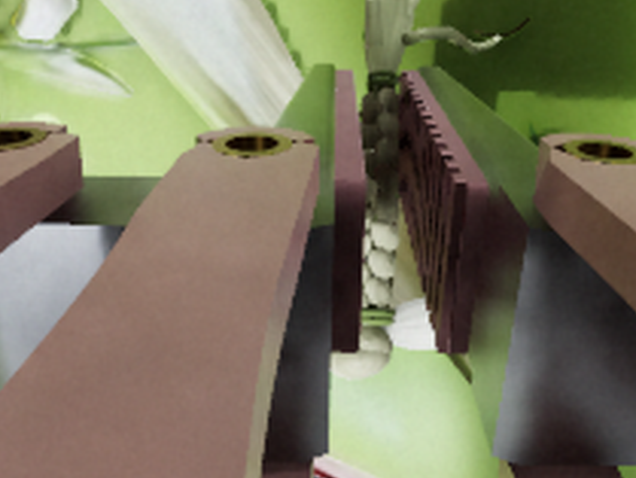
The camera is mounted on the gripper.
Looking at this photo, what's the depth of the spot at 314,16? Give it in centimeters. Approximately 18.5 centimeters.
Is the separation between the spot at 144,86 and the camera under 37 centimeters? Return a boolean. True
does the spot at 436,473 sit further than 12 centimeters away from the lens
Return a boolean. True
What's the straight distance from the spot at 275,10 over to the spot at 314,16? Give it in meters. Approximately 0.012 meters.
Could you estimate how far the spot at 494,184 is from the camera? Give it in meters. Approximately 0.054 meters.
